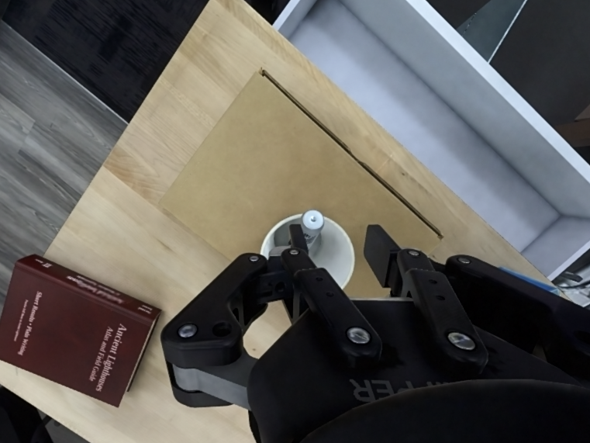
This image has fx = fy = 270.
Q: Check which of the grey angular panel at pixel <502, 12> and the dark red book at pixel <68, 310> is farther from the camera.
A: the grey angular panel
Q: i need the depth for the spot at pixel <143, 51>
Round it.
A: 116 centimeters
Q: What distance separates the dark red book at pixel <68, 310> from the grey angular panel at pixel <502, 12>? Round it.
A: 123 centimeters
Q: Estimate the distance between the camera and the spot at pixel <188, 108>. Round it.
A: 40 centimeters
Q: I want to know how far the spot at pixel <521, 152> is from the camera. Round it.
A: 58 centimeters
Q: For the spot at pixel <177, 253> and the spot at pixel <436, 70>, which is farther from the camera?
A: the spot at pixel <436, 70>
Q: Give the 3D distance separating the spot at pixel <177, 253> and the spot at pixel <387, 350>. Round it.
A: 43 centimeters
